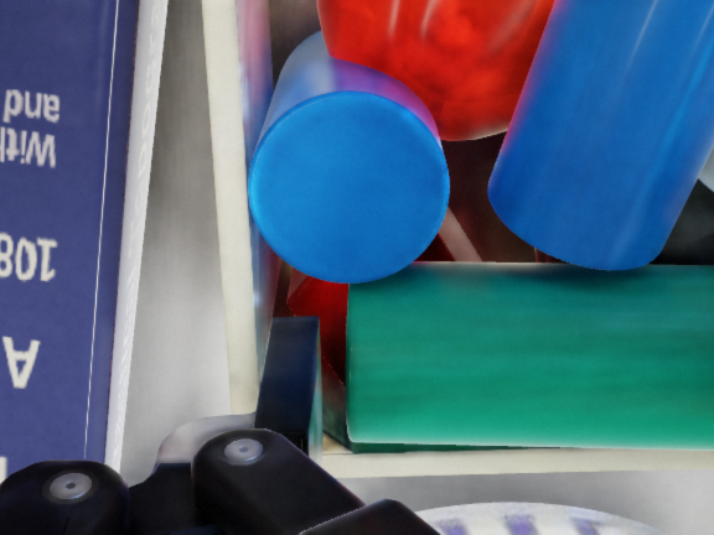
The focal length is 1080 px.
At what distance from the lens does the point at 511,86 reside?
16.9 centimetres

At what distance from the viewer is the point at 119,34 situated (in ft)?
0.56

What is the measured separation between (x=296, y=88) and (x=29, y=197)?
50 mm

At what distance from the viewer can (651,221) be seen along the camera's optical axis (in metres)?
0.16

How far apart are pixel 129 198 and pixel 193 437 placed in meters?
0.07

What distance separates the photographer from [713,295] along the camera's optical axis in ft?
0.53

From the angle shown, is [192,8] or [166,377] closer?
[192,8]

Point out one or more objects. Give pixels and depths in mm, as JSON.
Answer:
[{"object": "green cylinder", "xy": [688, 354], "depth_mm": 158}, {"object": "blue cylinder", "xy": [363, 187], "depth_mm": 158}]

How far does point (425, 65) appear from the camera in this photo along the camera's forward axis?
16.6 centimetres

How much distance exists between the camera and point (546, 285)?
16.5cm

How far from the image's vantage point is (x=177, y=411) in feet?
0.80

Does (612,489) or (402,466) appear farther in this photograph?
(612,489)

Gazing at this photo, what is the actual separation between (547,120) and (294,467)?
0.07 meters

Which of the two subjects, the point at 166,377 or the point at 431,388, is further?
the point at 166,377

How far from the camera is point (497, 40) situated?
16.3cm

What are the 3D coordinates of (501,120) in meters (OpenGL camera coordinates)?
(0.024, 0.024, -0.177)

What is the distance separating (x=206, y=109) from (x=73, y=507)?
0.397ft

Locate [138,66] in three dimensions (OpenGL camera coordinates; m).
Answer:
(-0.036, 0.033, -0.180)
